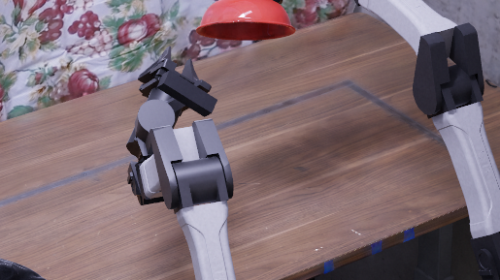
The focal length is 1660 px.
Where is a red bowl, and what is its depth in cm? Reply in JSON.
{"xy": [269, 21], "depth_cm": 263.9}
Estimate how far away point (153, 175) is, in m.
2.471
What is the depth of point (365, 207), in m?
2.850
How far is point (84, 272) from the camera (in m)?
2.692
